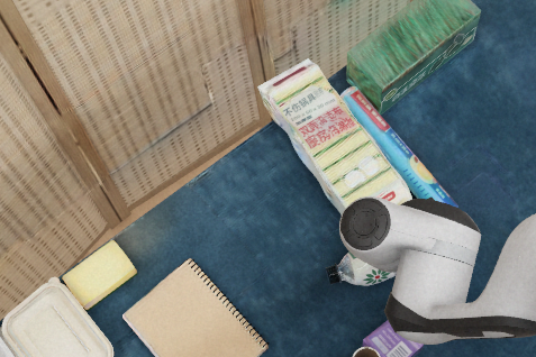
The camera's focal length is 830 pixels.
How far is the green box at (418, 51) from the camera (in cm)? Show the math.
Physical size: about 13.3 cm
Edge pixels: (391, 17), (434, 71)
Size in the image = sqrt((434 - 391)^2 + (71 - 17)^2) = 69 px
Distance = focal length * physical size / size in the image = 830 * 13.3 / 69 = 160.0 cm
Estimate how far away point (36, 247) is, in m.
2.00
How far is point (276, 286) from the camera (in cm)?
141.6
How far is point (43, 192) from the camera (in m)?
1.89
